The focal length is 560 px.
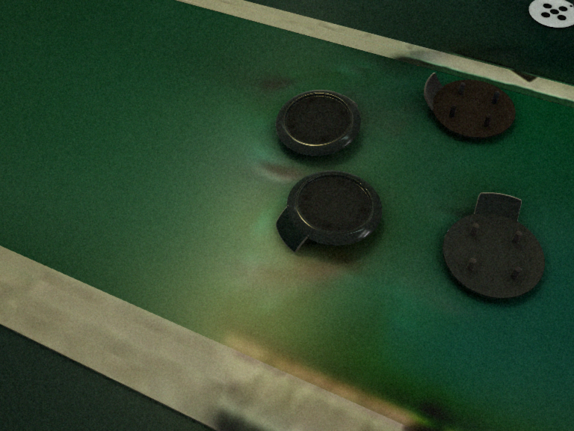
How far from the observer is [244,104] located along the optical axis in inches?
24.48

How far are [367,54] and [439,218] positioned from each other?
0.800ft

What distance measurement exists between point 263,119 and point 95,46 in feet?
0.815

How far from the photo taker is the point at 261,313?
474 millimetres

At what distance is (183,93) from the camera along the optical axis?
63.8 cm

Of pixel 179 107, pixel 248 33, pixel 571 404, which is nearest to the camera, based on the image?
pixel 571 404

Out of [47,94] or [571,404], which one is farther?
[47,94]

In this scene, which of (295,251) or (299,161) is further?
(299,161)

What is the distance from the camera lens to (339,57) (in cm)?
65.9

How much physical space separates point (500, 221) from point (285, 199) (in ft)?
0.659

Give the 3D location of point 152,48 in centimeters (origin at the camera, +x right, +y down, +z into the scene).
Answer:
(-16.2, -20.2, 68.8)

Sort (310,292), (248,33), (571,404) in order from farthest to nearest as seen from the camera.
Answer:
(248,33), (310,292), (571,404)

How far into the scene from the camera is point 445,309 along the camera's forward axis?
0.464 metres

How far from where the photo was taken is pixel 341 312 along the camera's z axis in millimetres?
469

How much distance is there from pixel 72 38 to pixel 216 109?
0.758 feet

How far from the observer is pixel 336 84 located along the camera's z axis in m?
0.633

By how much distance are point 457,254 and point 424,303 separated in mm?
56

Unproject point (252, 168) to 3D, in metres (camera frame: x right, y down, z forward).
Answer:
(-0.034, -0.047, 0.567)

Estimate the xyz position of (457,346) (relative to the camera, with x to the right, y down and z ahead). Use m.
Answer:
(0.137, 0.106, 0.445)

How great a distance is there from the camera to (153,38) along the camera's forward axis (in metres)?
0.699

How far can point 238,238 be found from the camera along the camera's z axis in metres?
0.519

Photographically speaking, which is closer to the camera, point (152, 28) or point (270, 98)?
point (270, 98)

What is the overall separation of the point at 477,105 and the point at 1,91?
1.751 ft
